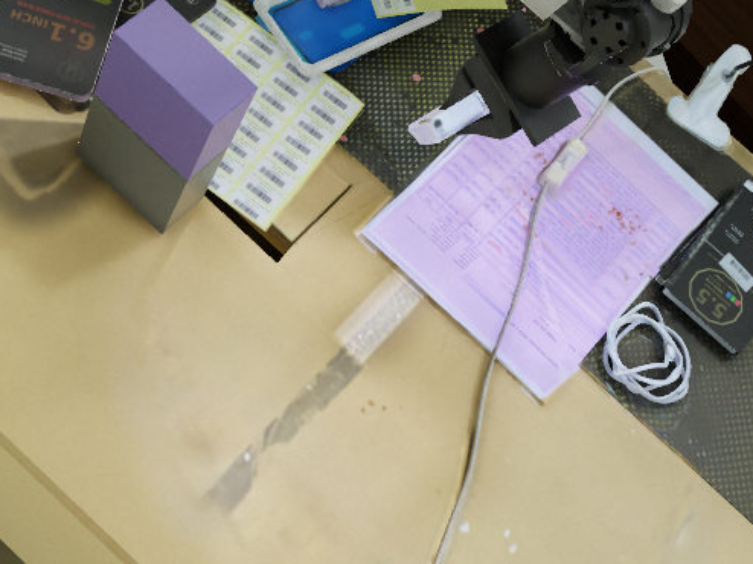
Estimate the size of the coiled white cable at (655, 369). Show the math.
Real size ≈ 8.8 cm
Edge pixels: (616, 320), (678, 399)
Apparent size = sqrt((678 - 616)^2 + (399 - 320)^2) = 100 px
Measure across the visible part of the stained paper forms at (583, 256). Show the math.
Real size ≈ 11.4 cm
Edge pixels: (538, 218), (633, 300)
Apparent size = sqrt((633 - 538)^2 + (300 - 218)^2) = 125 px
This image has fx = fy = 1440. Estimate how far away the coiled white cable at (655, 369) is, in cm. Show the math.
Depth = focal length * real size / apparent size = 1440 * 8.8 / 100 = 126.7 cm
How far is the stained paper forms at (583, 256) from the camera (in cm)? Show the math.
Depth = focal length * real size / apparent size = 1440 * 11.4 / 125 = 131.3 cm
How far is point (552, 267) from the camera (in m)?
1.296
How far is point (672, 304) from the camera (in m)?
1.329
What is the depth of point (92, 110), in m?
1.125
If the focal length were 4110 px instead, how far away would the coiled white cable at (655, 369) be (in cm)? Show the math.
Depth = focal length * real size / apparent size = 4110 * 8.8 / 100 = 361.7 cm
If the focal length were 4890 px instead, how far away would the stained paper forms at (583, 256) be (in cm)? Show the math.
Depth = focal length * real size / apparent size = 4890 * 11.4 / 125 = 446.0 cm
